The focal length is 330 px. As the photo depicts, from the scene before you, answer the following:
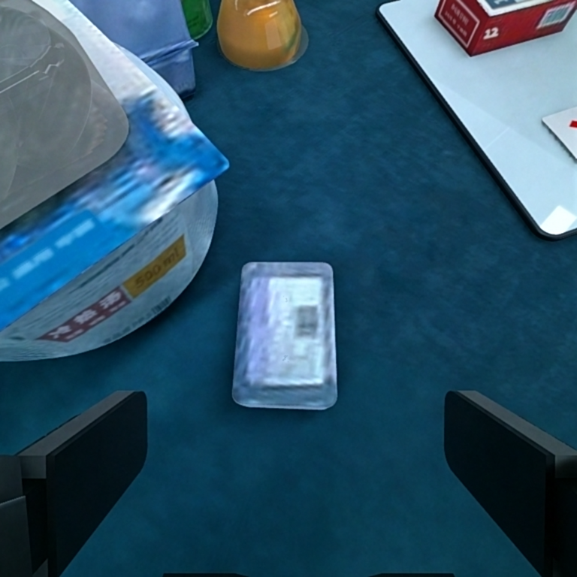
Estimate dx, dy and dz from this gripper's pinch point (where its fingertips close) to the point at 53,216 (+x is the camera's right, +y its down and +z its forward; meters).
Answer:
(-0.083, -0.063, 0.013)

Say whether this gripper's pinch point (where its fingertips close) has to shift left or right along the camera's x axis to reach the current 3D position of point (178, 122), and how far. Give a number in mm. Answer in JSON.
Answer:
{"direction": "left", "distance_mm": 44}

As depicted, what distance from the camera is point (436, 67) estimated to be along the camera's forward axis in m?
0.315

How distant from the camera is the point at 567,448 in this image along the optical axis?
0.197ft

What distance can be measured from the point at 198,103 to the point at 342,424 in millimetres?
300

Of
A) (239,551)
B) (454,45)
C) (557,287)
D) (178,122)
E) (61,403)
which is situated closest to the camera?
(178,122)

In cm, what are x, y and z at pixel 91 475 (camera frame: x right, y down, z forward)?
(-4.0, 3.8, 6.8)

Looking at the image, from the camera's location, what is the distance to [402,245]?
251mm

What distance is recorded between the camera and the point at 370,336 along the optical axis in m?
0.226

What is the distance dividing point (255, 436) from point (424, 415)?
0.348 feet

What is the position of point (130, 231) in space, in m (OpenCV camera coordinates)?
(-0.054, -0.019, 0.114)

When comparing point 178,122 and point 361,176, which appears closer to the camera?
point 178,122

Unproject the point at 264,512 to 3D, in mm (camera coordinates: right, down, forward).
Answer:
(-13, 127, 189)

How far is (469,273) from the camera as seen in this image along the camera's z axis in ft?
0.794

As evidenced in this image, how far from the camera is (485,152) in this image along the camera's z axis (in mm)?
276

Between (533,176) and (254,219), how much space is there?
8.88 inches

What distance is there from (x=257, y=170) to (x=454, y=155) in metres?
0.168

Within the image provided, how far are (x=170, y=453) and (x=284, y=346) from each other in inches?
3.77

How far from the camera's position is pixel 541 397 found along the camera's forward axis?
21.0cm

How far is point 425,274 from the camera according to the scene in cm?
24.2

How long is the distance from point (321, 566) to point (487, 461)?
0.155 m

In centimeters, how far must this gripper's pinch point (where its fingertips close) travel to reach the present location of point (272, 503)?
12.4

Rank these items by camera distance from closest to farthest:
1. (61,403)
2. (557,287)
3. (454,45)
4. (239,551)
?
(239,551) → (61,403) → (557,287) → (454,45)

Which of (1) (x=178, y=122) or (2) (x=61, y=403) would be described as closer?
(1) (x=178, y=122)

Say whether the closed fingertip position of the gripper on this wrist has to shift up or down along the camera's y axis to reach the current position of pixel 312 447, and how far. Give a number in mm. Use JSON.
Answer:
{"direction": "down", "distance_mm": 57}

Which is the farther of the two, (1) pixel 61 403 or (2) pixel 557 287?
(2) pixel 557 287

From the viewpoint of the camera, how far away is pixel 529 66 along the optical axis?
0.314m
